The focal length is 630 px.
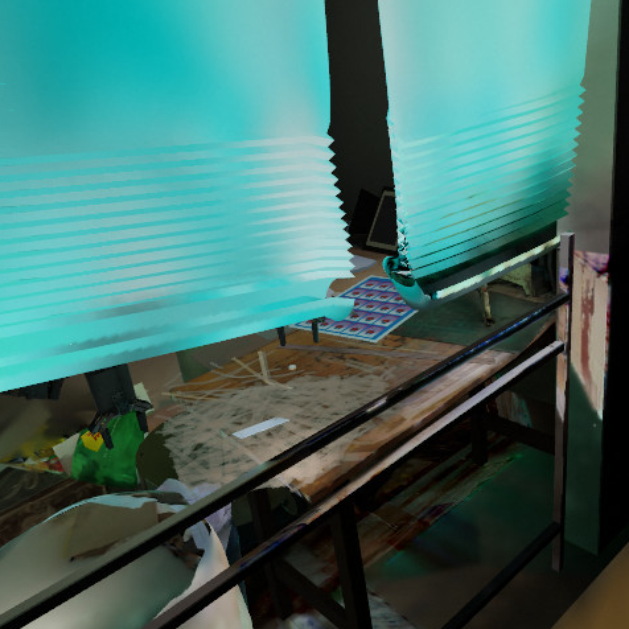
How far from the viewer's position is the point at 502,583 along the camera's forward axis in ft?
5.55

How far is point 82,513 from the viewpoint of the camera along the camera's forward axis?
1.26 m

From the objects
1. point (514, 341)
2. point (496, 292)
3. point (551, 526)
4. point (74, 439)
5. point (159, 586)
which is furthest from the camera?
point (74, 439)

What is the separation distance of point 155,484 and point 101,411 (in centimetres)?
70.8

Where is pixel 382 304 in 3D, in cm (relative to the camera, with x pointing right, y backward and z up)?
(22.3, -207.4, 2.7)

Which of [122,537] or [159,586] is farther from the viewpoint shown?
[122,537]

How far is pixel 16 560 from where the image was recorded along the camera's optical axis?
1.16 m

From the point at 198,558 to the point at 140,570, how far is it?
4.06 inches

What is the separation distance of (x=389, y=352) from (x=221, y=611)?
829 millimetres

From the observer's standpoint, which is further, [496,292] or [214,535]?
[496,292]

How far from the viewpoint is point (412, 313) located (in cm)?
196.5

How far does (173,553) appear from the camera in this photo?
44.43 inches

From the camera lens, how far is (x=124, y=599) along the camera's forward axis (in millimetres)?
1035

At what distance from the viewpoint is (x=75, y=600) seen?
41.11 inches

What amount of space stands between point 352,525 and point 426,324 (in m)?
0.68

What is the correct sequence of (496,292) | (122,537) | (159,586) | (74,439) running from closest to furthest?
(159,586)
(122,537)
(496,292)
(74,439)

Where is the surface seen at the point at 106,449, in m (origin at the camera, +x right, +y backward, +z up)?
(-0.880, -2.665, -0.581)

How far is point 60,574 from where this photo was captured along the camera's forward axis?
1.11 metres

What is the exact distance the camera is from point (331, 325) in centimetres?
197.5

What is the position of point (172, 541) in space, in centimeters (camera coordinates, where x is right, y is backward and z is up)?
(-26.1, -115.3, -42.0)

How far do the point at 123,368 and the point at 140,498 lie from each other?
323mm

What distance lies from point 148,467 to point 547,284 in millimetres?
1453

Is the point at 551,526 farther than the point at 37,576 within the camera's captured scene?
Yes
